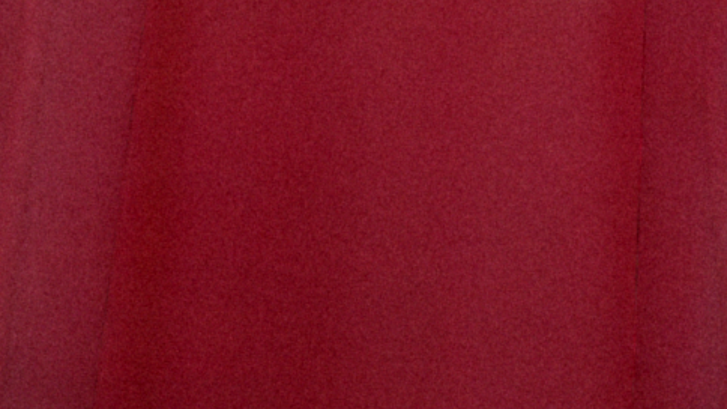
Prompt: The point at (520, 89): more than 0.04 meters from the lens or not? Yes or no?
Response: Yes.

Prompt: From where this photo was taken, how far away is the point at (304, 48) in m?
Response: 0.052 meters.

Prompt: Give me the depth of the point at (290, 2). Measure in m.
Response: 0.053 meters.

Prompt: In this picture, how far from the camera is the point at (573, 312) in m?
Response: 0.049 meters.

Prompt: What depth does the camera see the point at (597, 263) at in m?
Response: 0.049 meters.

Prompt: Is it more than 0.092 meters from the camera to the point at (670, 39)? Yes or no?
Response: No.

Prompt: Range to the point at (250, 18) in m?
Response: 0.053 meters.

